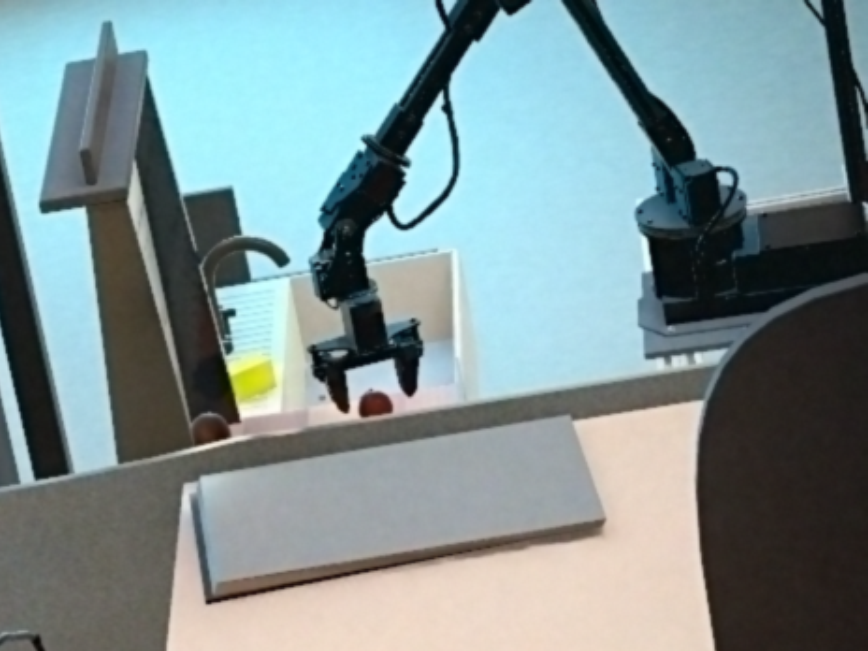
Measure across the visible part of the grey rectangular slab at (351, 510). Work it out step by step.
Real size ≈ 30.9 cm
Edges: (196, 541), (587, 464)
Apparent size = √((587 − 196)² + (541 − 464)²) = 399 px
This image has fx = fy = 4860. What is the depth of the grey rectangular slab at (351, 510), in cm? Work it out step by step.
Depth = focal length × real size ÷ apparent size = 4860 × 30.9 ÷ 399 = 376.4 cm
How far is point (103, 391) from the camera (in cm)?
603.5
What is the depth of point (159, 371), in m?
4.06
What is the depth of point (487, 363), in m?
5.88
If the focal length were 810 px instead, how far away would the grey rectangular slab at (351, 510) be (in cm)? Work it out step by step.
Depth = focal length × real size ÷ apparent size = 810 × 30.9 ÷ 399 = 62.7 cm
